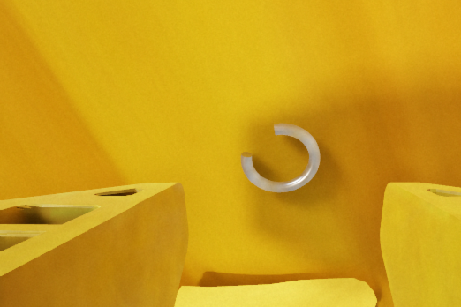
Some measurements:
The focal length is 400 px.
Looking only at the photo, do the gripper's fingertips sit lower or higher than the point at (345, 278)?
Higher

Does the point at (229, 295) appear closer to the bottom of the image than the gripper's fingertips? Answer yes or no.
Yes

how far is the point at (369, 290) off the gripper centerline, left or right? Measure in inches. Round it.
1 inch right

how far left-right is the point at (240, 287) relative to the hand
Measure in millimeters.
12 millimeters left

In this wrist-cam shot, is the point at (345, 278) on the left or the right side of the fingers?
Right

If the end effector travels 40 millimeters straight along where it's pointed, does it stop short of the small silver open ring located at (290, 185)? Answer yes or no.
No

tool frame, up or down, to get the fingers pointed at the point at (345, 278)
Down

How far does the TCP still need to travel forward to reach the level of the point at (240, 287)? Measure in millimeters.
About 23 millimeters

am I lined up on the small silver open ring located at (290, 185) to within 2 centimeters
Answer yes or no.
Yes

